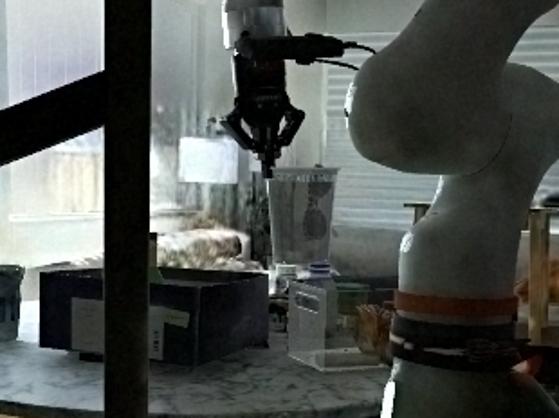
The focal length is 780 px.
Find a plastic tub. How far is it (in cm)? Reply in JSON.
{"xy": [294, 229], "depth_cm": 113.4}
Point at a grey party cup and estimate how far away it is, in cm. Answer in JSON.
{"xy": [2, 318], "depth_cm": 130.3}
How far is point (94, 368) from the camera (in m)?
1.155
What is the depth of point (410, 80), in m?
0.636
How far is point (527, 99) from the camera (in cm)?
70.5
